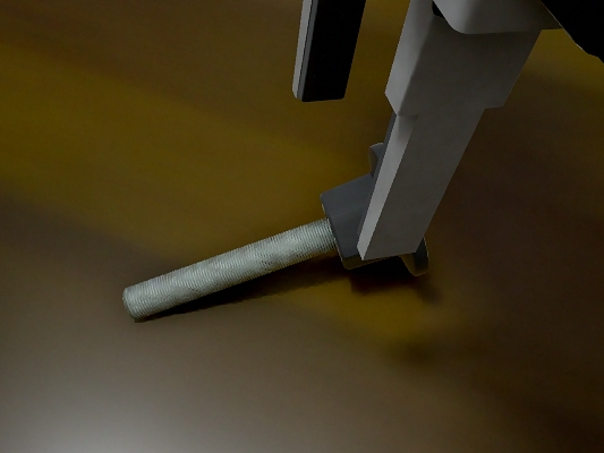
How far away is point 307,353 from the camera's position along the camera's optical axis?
0.195 metres

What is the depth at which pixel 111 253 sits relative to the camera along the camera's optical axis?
0.217 meters

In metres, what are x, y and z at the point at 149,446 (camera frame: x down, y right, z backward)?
(0.056, -0.039, -0.180)

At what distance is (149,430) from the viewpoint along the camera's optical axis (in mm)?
182

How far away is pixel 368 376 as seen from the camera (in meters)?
0.191

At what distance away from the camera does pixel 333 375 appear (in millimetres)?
191

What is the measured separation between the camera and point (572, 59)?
0.895 ft

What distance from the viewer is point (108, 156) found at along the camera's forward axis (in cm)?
24.2

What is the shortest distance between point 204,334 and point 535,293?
9.8cm

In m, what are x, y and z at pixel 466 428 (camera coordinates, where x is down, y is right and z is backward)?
(0.053, 0.043, -0.182)

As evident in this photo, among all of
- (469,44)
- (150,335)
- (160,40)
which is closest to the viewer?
(469,44)

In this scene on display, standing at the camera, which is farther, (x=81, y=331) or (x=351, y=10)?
(x=81, y=331)

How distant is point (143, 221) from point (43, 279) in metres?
0.034

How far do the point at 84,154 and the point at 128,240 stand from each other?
1.66 inches

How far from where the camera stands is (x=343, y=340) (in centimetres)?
19.8

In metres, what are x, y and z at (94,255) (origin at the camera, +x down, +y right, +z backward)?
(0.009, -0.063, -0.217)

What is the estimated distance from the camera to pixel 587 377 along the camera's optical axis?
0.624 ft

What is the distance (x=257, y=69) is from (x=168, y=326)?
4.49 inches

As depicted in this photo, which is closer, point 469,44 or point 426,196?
point 469,44

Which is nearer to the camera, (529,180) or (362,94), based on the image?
(529,180)

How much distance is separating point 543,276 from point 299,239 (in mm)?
76

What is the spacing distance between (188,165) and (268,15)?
88 millimetres

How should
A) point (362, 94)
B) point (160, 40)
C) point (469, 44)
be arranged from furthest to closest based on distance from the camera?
point (160, 40)
point (362, 94)
point (469, 44)
